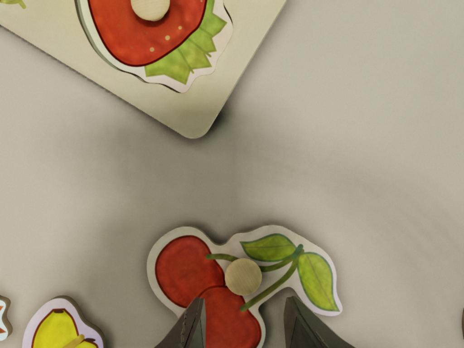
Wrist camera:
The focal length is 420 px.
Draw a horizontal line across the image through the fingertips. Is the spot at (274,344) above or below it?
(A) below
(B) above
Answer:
(A) below
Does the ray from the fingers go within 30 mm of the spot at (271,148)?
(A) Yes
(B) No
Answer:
(A) Yes
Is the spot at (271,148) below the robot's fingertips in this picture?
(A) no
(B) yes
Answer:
(A) no
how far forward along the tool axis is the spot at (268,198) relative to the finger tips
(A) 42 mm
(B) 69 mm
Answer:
(A) 42 mm
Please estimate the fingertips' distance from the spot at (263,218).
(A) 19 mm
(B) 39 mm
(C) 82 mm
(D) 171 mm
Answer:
(B) 39 mm
